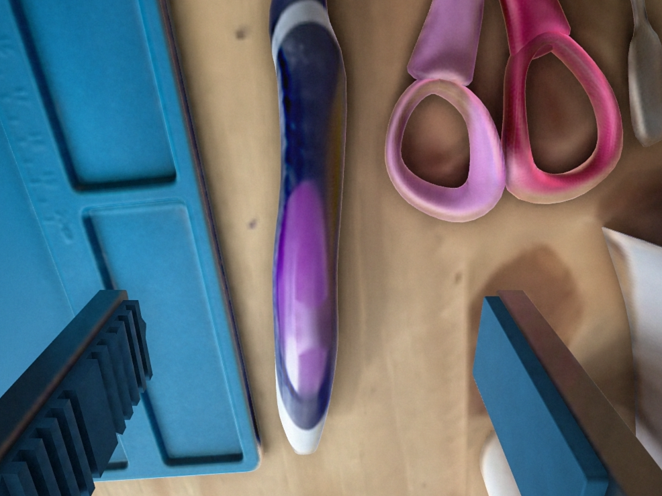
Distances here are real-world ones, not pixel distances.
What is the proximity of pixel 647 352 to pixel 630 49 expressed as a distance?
0.083 m

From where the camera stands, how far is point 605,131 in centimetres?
11.1

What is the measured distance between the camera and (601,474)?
0.063 metres

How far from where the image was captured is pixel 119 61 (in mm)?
109

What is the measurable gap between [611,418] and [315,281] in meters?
0.068

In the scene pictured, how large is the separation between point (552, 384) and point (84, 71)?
11.5 centimetres

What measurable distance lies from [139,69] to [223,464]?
12.2 centimetres

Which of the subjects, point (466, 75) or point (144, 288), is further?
point (144, 288)

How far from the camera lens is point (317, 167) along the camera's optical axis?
0.356ft

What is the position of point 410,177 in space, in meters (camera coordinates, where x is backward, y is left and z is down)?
(-0.114, -0.019, -0.017)

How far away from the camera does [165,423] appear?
0.508 feet

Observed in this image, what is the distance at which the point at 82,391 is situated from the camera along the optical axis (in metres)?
0.080

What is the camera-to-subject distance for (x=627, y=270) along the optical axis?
128mm

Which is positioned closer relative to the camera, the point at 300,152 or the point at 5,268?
the point at 300,152

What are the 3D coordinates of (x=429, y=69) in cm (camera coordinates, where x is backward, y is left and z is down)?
(-10.4, -2.1, -3.8)

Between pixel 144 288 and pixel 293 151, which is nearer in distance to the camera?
pixel 293 151

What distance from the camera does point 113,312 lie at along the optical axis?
0.099m
